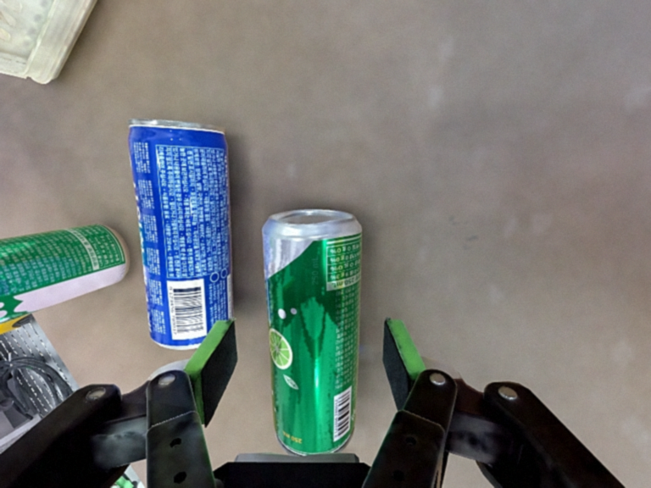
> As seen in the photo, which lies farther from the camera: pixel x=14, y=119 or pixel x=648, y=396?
pixel x=14, y=119
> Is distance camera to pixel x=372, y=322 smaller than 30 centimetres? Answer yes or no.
yes
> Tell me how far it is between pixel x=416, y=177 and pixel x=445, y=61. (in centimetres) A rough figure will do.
6 centimetres
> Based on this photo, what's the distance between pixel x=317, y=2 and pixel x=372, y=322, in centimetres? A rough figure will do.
18 centimetres
